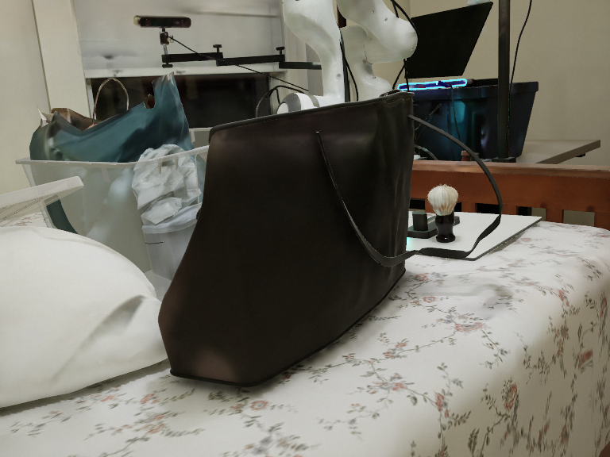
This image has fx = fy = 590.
1. Which is closer: the brush seen at x=439, y=204, the surface at x=133, y=393?
The surface at x=133, y=393
2. Which is closer: the dark handbag seen at x=292, y=236, the surface at x=495, y=254?
The dark handbag seen at x=292, y=236
3. Which is closer: the surface at x=187, y=413, the surface at x=187, y=142?
The surface at x=187, y=413
4. Which is closer: the surface at x=422, y=115, the surface at x=108, y=387?
The surface at x=108, y=387
5. Does the surface at x=114, y=49 fall at a range of less than 4 metres from the camera?
Yes
6. How far from the brush seen at x=439, y=204 is the dark handbag seen at x=292, y=236, in metres? A rough figure will do.
0.51 metres
